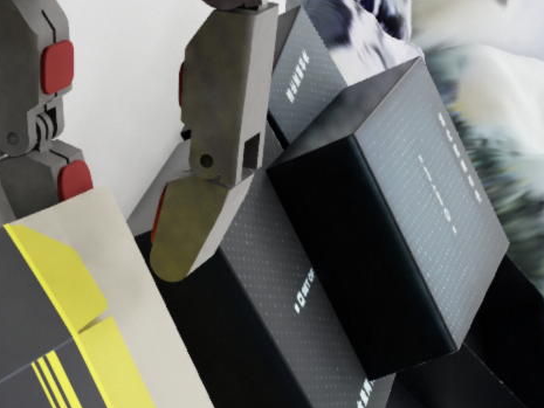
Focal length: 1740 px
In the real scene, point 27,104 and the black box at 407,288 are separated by 0.253 m, point to point.
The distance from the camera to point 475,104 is 1.354 m.
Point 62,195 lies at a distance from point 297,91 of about 0.265 m.
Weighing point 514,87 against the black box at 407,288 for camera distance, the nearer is the black box at 407,288.
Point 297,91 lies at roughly 0.991 m from the camera.
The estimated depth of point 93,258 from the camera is 0.752 m.
